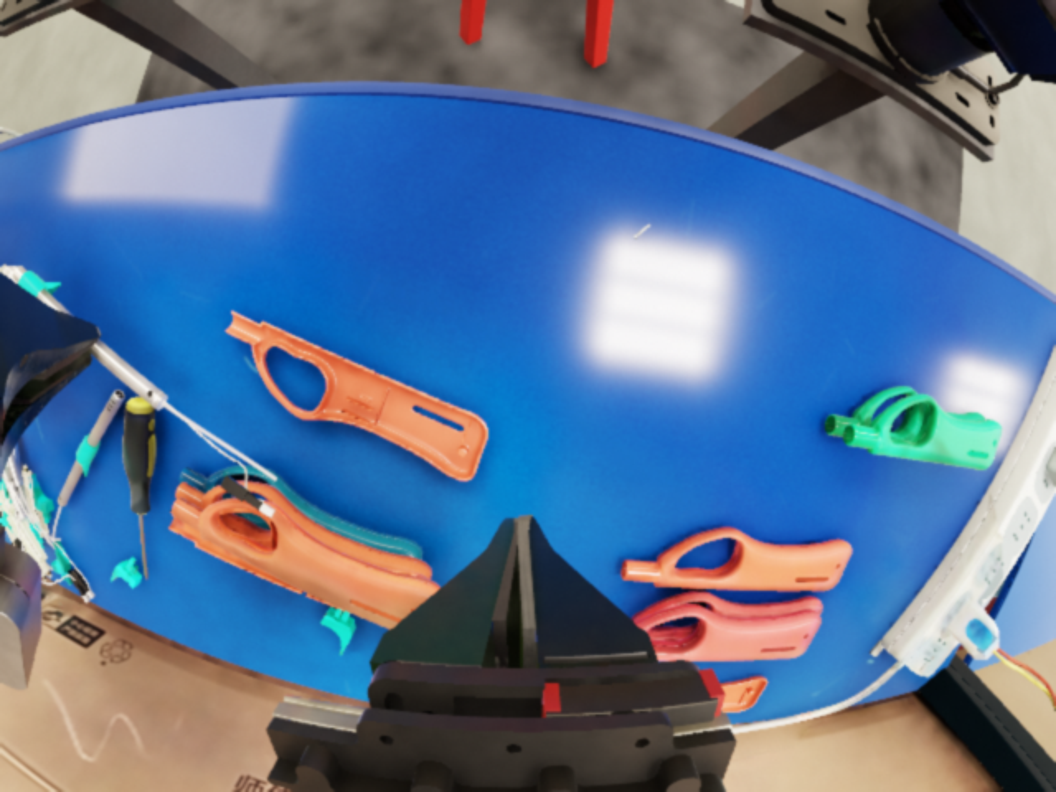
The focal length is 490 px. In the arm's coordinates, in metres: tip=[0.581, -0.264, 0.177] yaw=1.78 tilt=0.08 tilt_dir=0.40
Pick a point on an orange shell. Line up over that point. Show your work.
Orange shell: pixel (827, 566)
Spot straight below the gripper: (521, 460)
Gap right in the picture ≈ 0.190 m
Gap up in the picture ≈ -0.072 m
Picture right, in the arm's axes = (cos(yaw), sin(yaw)) = (cos(1.78), sin(1.78)) = (-0.208, 0.978)
Picture up, in the arm's axes = (-sin(yaw), cos(yaw)) = (-0.978, -0.208)
Move = gap right × picture right + gap up × picture up = 0.190 × (-0.208, 0.978) + (-0.072) × (-0.978, -0.208) = (0.031, 0.201) m
Goal = tip + move = (0.581, -0.264) + (0.031, 0.201) = (0.612, -0.063) m
Length of the move = √(0.031² + 0.201²) = 0.203 m
Lined up before the move (within 0.02 m)? 0.203 ≥ 0.02, so no
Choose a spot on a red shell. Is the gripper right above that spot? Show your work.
Red shell: pixel (774, 634)
Spot straight below the gripper: (521, 460)
Gap right in the picture ≈ 0.152 m
Gap up in the picture ≈ -0.108 m
Picture right, in the arm's axes = (cos(yaw), sin(yaw)) = (cos(1.78), sin(1.78)) = (-0.208, 0.978)
Picture up, in the arm's axes = (-sin(yaw), cos(yaw)) = (-0.978, -0.208)
Move = gap right × picture right + gap up × picture up = 0.152 × (-0.208, 0.978) + (-0.108) × (-0.978, -0.208) = (0.074, 0.171) m
Goal = tip + move = (0.581, -0.264) + (0.074, 0.171) = (0.655, -0.093) m
Length of the move = √(0.074² + 0.171²) = 0.186 m
Lined up (within 0.02 m)? 0.186 ≥ 0.02, so no
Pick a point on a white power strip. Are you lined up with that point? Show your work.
White power strip: pixel (1027, 507)
Spot straight below the gripper: (521, 460)
Gap right in the picture ≈ 0.397 m
Gap up in the picture ≈ -0.051 m
Picture right, in the arm's axes = (cos(yaw), sin(yaw)) = (cos(1.78), sin(1.78)) = (-0.208, 0.978)
Picture up, in the arm's axes = (-sin(yaw), cos(yaw)) = (-0.978, -0.208)
Move = gap right × picture right + gap up × picture up = 0.397 × (-0.208, 0.978) + (-0.051) × (-0.978, -0.208) = (-0.033, 0.399) m
Goal = tip + move = (0.581, -0.264) + (-0.033, 0.399) = (0.548, 0.135) m
Length of the move = √((-0.033)² + 0.399²) = 0.400 m
Lined up (within 0.02 m)? 0.400 ≥ 0.02, so no
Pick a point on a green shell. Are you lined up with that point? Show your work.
Green shell: pixel (858, 419)
Spot straight below the gripper: (521, 460)
Gap right in the picture ≈ 0.194 m
Gap up in the picture ≈ 0.021 m
Picture right, in the arm's axes = (cos(yaw), sin(yaw)) = (cos(1.78), sin(1.78)) = (-0.208, 0.978)
Picture up, in the arm's axes = (-sin(yaw), cos(yaw)) = (-0.978, -0.208)
Move = gap right × picture right + gap up × picture up = 0.194 × (-0.208, 0.978) + 0.021 × (-0.978, -0.208) = (-0.061, 0.185) m
Goal = tip + move = (0.581, -0.264) + (-0.061, 0.185) = (0.520, -0.079) m
Length of the move = √((-0.061)² + 0.185²) = 0.195 m
Lined up (within 0.02 m)? 0.195 ≥ 0.02, so no
